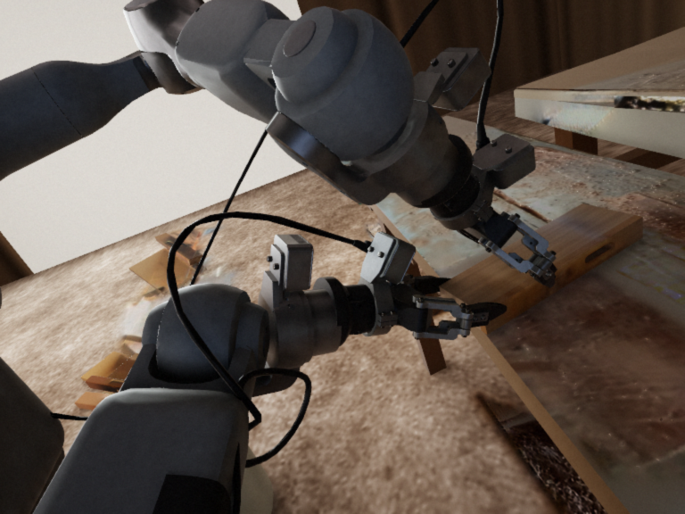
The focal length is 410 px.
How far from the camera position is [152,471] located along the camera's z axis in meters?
0.228

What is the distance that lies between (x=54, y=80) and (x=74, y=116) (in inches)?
1.55

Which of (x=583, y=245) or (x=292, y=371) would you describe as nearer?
(x=292, y=371)

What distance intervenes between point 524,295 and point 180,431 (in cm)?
36.4

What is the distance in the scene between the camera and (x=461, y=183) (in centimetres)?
33.3

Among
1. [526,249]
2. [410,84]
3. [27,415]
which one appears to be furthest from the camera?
[526,249]

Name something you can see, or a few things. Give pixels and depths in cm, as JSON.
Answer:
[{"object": "machine table", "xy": [622, 121], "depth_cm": 77.0}]

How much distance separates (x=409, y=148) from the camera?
29.4cm

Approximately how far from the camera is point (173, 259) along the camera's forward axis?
29.6cm

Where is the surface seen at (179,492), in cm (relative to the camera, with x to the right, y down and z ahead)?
(-8.7, 12.5, 21.9)

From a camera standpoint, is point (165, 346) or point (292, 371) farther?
point (292, 371)

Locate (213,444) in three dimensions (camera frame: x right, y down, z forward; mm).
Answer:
(-76, 111, 243)

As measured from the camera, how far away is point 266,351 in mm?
348

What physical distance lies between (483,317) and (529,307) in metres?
0.081

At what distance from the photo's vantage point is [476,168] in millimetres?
374

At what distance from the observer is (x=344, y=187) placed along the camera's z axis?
1.014 ft

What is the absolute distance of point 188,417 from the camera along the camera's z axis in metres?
0.255

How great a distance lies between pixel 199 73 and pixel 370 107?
0.650 ft
